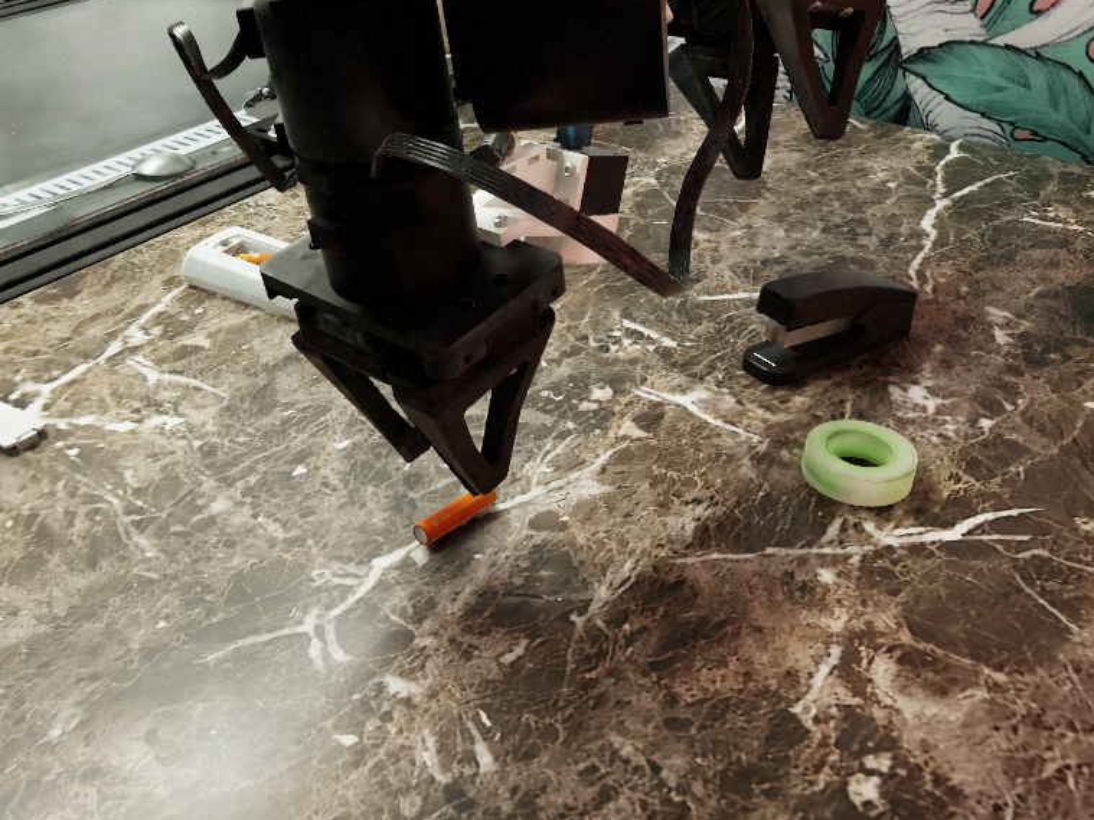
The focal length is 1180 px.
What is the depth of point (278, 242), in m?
0.71
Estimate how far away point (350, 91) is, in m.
0.36
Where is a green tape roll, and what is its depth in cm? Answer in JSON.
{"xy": [819, 441], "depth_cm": 53.9}
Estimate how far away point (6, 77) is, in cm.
105.2
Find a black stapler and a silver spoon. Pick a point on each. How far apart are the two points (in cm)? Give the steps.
Black stapler: pixel (809, 319), depth ~ 59.4 cm
Silver spoon: pixel (166, 163), depth ~ 84.3 cm
Gap in the image plane ~ 40.1 cm
Depth gap = 84.3 - 59.4 = 24.9 cm
Straight-line distance = sqrt(gap in the image plane**2 + depth gap**2) = sqrt(40.1**2 + 24.9**2) = 47.2 cm
